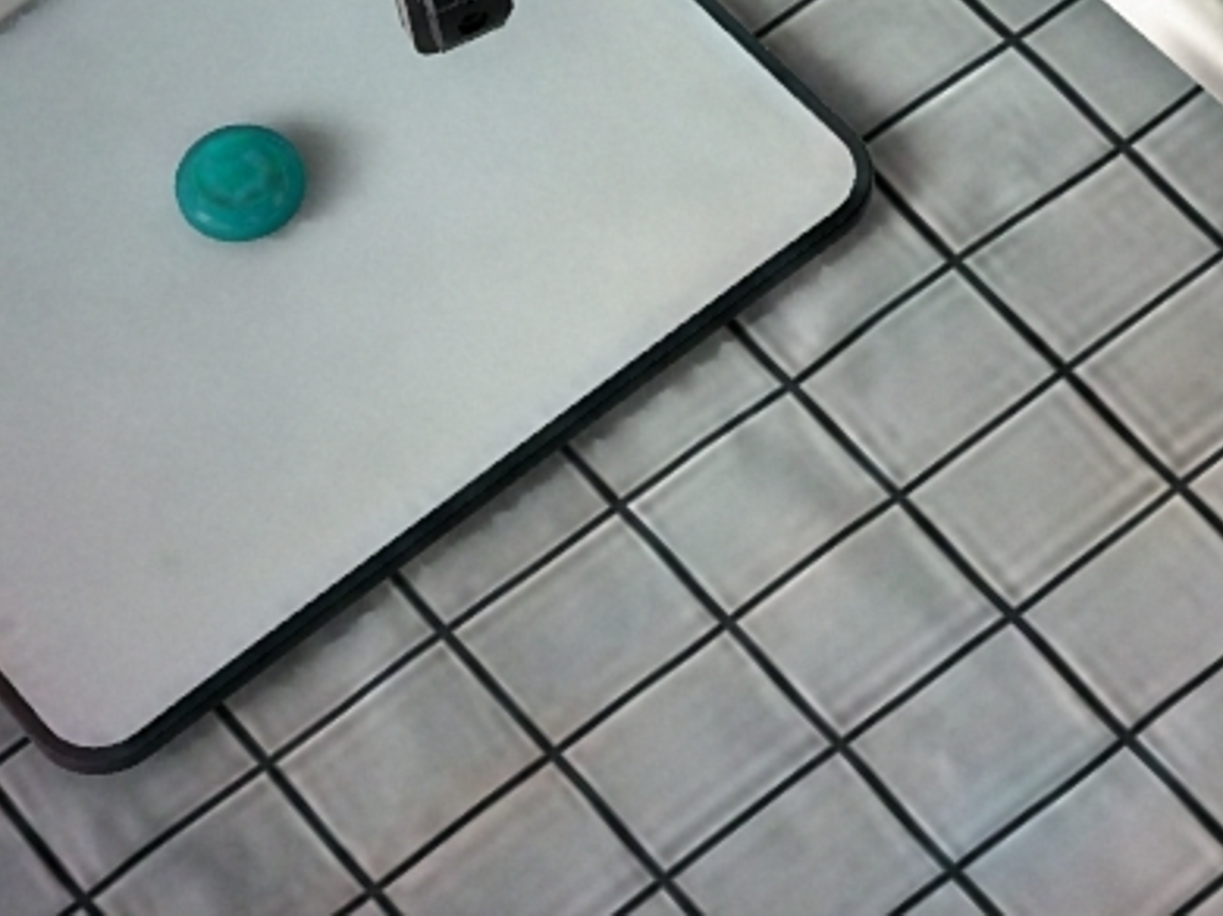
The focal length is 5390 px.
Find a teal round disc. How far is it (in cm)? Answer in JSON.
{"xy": [264, 186], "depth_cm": 119.1}
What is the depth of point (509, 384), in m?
1.173
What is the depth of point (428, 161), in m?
1.204
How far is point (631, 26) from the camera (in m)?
1.220
